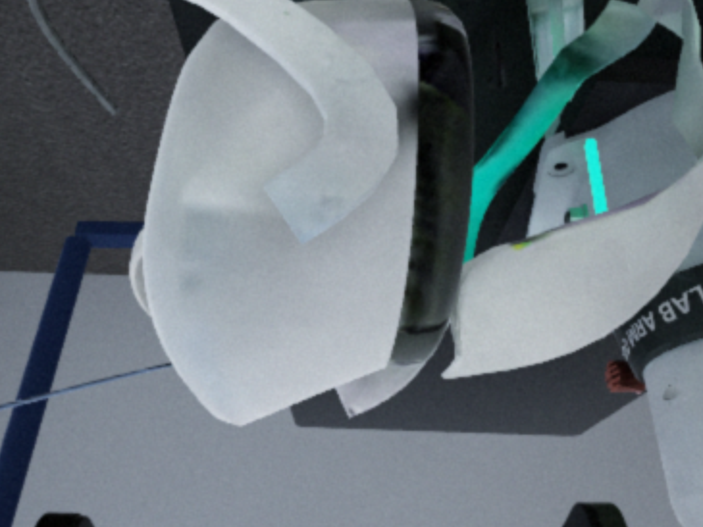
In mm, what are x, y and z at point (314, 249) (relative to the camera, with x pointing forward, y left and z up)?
(163, 11, 4)

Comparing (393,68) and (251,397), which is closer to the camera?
(393,68)

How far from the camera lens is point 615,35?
26.5cm

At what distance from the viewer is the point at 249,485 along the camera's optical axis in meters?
1.897

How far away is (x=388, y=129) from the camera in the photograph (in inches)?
5.90

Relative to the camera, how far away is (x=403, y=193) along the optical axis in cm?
16.8

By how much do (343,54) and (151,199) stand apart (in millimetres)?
69

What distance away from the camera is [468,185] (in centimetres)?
17.4

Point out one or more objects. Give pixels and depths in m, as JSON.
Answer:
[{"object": "vr headset", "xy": [299, 114], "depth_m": 0.164}]

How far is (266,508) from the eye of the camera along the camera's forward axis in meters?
1.862

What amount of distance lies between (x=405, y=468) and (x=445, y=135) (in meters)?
1.914

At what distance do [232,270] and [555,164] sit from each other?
273 mm

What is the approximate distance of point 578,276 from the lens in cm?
21.0

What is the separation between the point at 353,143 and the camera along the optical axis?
147 millimetres

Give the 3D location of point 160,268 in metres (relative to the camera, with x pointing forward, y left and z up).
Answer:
(0.154, 0.052, -0.001)

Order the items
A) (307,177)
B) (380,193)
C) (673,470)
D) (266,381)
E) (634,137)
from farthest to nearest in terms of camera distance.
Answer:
(634,137), (673,470), (266,381), (380,193), (307,177)

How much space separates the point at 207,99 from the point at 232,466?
1944 millimetres

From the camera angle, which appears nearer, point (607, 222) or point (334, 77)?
point (334, 77)
